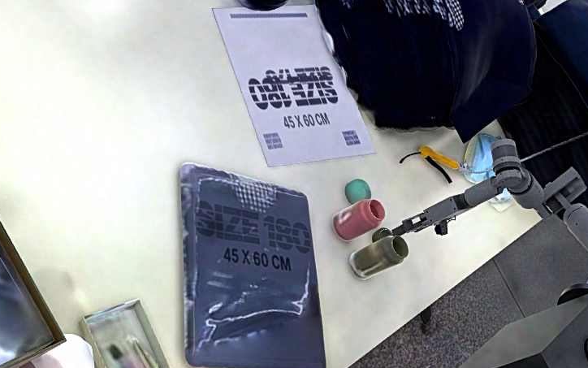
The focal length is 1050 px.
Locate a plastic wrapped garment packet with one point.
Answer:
(259, 290)

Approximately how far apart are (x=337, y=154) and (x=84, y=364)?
1105 millimetres

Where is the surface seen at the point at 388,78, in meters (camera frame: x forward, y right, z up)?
(2.885, 0.261, 0.291)

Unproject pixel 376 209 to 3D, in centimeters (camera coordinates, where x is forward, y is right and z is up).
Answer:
(261.7, 20.6, -6.5)

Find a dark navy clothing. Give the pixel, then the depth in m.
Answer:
[499,76], 3.148 m

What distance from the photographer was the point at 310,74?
9.257 feet

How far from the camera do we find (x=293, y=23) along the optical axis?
2859 millimetres

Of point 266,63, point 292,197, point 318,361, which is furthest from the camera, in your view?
point 266,63

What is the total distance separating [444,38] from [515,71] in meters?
0.487

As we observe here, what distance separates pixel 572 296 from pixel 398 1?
1.019m

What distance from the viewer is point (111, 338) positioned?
2.076 meters

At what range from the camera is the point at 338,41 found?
2.907 metres

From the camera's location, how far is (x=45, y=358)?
179.6 centimetres

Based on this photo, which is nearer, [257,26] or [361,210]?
[361,210]

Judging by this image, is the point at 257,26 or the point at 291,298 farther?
the point at 257,26

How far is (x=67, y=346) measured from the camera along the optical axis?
1.837 metres

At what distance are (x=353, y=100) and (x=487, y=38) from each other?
43.3 cm

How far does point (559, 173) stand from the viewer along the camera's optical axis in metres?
3.331

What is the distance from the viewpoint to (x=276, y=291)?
2383 millimetres
